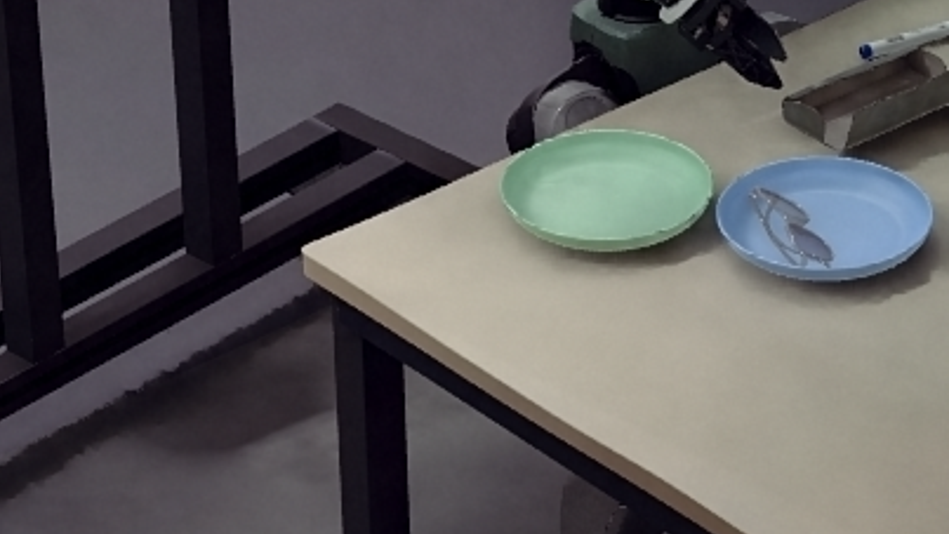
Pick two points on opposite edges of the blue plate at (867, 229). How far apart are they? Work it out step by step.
Physical size ≈ 18.9 cm
Opposite edges: (716, 218), (932, 218)
Apparent size = 932 − 716 = 216 px
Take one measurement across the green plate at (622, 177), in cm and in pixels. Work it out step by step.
Physical size ≈ 19.0 cm
Opposite edges: (499, 190), (712, 190)
Apparent size = 712 − 499 = 213 px
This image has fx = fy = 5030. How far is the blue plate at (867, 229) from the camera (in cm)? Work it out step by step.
Distance from the camera = focal length × physical size / apparent size = 5030 × 18.9 / 216 = 440.1 cm
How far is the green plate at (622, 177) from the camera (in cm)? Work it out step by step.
Distance from the camera = focal length × physical size / apparent size = 5030 × 19.0 / 213 = 448.7 cm
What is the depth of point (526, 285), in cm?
440.9
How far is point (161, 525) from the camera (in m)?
5.502
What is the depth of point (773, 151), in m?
4.580
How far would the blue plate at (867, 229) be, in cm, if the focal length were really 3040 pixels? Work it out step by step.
Distance from the camera = focal length × physical size / apparent size = 3040 × 18.9 / 216 = 266.0 cm
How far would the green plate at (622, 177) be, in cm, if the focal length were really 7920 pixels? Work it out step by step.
Distance from the camera = focal length × physical size / apparent size = 7920 × 19.0 / 213 = 706.5 cm
